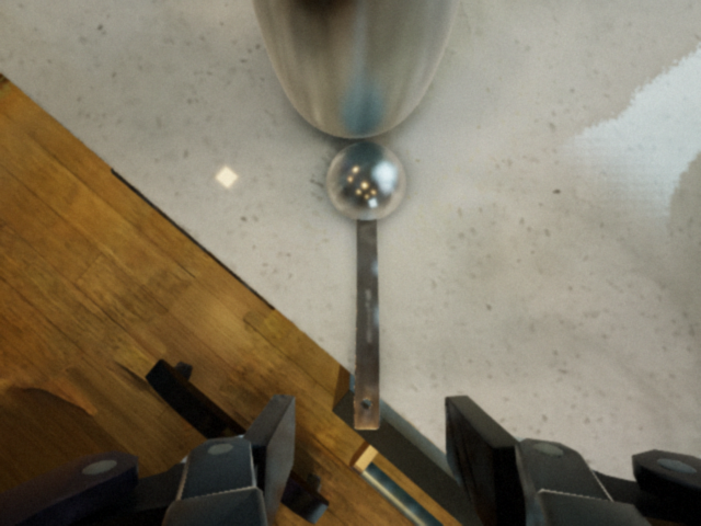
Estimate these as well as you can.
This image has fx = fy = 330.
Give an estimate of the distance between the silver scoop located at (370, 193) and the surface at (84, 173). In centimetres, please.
Approximately 136.1 cm.

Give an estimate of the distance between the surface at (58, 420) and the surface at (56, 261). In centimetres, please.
Approximately 51.3 cm.

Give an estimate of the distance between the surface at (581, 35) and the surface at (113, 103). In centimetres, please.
Approximately 27.1 cm.

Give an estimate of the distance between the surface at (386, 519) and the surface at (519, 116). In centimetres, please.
Approximately 121.5 cm.

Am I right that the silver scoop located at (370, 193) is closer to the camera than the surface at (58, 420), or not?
Yes.

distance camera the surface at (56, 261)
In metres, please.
Approximately 1.108 m.

